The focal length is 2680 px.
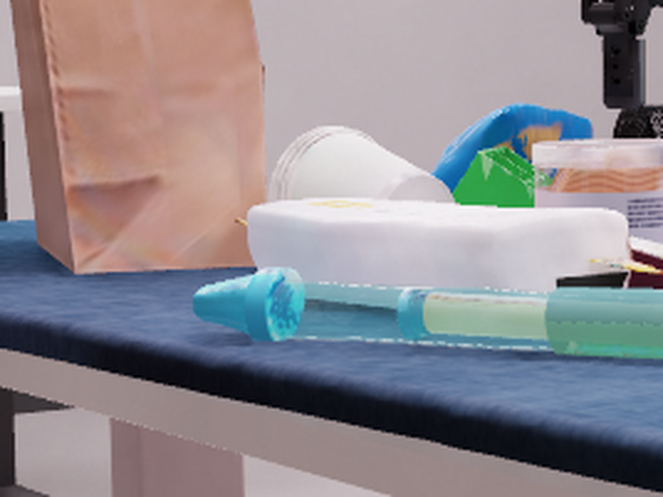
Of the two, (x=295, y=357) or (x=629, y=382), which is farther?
(x=295, y=357)

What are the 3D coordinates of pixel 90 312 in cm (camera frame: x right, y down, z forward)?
(-11.6, 3.1, 130.1)

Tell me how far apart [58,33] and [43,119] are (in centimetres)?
7.9

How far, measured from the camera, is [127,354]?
1.200 m

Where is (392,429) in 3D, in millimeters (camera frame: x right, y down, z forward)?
(23, 69, 1020)

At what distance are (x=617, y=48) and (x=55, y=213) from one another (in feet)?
1.128

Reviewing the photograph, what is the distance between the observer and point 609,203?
1.456 metres

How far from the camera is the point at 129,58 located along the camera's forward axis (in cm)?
148.3

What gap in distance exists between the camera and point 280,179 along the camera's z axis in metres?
1.525

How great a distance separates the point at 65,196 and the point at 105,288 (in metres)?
0.082

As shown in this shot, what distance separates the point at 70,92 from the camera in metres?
1.476

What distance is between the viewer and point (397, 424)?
3.337 feet

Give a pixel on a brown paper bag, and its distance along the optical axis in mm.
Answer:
(127,166), 1485 mm

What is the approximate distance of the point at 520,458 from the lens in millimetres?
948

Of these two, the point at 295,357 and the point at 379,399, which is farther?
the point at 295,357

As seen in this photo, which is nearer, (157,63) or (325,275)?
(325,275)

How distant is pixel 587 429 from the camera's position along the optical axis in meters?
0.916

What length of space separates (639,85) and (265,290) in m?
0.344
